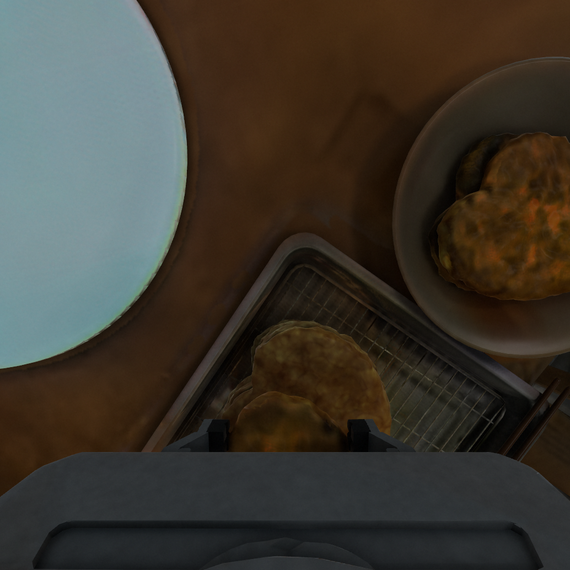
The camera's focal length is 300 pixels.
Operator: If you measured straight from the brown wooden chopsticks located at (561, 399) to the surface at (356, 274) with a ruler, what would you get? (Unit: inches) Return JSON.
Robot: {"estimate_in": 8.4}
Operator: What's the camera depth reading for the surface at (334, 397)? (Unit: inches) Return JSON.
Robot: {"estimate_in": 8.5}
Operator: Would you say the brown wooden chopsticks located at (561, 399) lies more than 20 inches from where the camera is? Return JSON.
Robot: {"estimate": false}
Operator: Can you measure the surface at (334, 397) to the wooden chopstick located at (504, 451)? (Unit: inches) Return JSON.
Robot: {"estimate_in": 7.0}
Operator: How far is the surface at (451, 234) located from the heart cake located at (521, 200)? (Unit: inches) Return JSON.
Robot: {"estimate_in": 2.2}
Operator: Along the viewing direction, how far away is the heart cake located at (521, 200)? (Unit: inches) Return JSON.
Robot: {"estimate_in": 8.9}
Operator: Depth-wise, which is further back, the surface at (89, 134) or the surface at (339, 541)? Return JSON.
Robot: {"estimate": "surface at (89, 134)"}
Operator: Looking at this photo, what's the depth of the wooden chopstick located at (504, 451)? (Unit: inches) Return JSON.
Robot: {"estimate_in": 10.1}
